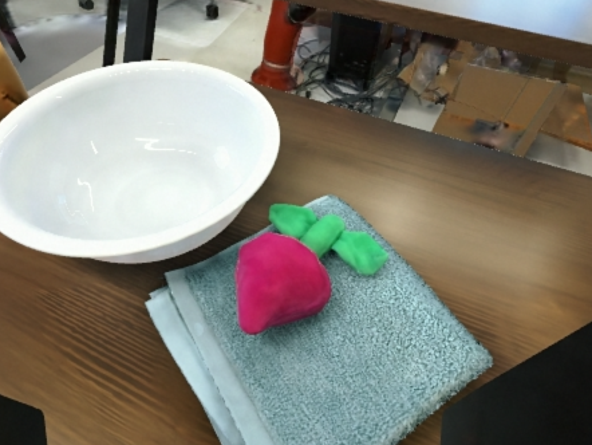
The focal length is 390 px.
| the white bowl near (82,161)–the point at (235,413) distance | 0.257m |
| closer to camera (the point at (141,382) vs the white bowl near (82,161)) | the point at (141,382) |
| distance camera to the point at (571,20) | 0.284m |
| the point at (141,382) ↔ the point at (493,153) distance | 0.368m |
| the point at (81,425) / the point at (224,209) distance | 0.155m |
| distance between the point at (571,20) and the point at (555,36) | 0.033m |
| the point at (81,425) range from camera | 0.228m |
